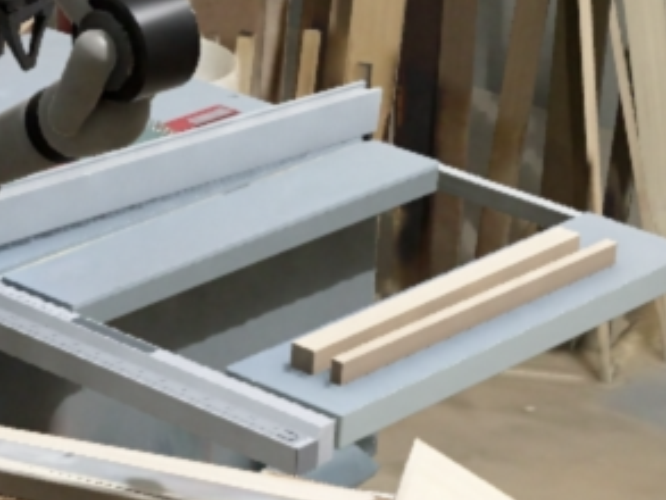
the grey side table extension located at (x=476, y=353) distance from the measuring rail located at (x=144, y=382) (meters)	0.3
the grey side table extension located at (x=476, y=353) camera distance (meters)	2.8
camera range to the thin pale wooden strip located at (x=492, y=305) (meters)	2.9
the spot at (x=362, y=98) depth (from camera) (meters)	3.3
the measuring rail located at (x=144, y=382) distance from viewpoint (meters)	2.8
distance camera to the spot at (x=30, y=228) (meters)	3.0
